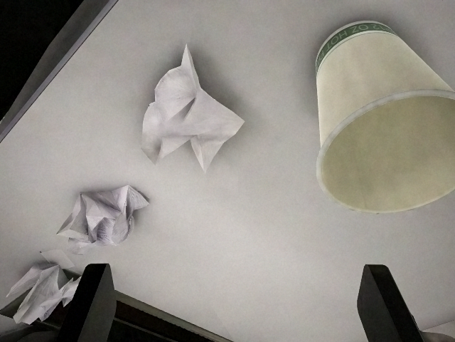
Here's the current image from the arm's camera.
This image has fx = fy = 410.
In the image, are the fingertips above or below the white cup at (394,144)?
Below
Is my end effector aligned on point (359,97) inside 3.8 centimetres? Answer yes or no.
No
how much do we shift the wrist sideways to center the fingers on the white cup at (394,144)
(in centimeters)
10.9 centimetres to the right
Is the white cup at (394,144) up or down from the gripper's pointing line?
Down
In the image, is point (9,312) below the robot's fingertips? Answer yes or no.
Yes
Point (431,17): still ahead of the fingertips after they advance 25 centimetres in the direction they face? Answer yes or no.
No
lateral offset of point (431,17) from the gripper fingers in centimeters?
13.1 centimetres to the right
